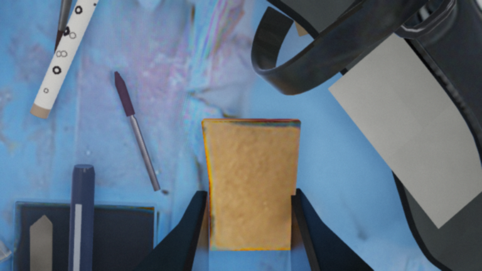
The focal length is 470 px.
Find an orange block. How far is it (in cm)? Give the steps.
Pixel: (241, 214)
Endpoints: (251, 118), (251, 250)
Size in the image = 250 − 118 = 132 px
True size ≈ 5.5 cm
Distance = focal length × true size ÷ size in the image = 470 × 5.5 ÷ 132 = 19.6 cm
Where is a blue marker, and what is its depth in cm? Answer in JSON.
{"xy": [85, 243], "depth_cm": 19.6}
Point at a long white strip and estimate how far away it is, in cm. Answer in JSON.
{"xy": [55, 68], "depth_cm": 18.9}
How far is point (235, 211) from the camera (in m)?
0.19
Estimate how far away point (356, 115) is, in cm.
18.3
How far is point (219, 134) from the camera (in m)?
0.19
